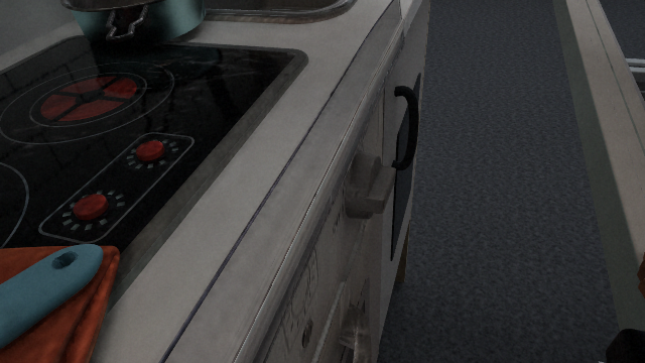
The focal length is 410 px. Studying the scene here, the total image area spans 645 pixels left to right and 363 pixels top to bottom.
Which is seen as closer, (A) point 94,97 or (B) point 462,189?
(A) point 94,97

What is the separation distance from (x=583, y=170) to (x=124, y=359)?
125.9 cm

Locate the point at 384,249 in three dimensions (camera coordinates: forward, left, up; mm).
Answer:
(464, -70, -76)

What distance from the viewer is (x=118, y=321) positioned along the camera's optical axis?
0.408ft

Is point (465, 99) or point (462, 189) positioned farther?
point (465, 99)

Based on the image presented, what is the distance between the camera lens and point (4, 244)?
147mm

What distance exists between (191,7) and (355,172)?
0.548ft

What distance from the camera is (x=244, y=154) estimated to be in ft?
0.608

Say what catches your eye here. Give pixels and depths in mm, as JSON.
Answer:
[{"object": "oven knob", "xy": [362, 182], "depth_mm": 238}]

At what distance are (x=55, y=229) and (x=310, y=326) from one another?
12.4cm

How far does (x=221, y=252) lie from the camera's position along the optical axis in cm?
14.2

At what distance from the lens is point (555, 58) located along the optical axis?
1629mm

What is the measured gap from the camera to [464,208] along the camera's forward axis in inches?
41.00

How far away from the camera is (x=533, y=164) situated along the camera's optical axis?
115.0 centimetres

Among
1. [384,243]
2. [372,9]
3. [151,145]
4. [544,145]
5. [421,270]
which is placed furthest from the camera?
[544,145]

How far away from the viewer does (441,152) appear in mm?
1222

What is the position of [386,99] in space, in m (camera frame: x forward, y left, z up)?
(0.326, -0.051, 0.065)

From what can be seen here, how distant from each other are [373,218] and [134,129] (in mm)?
195
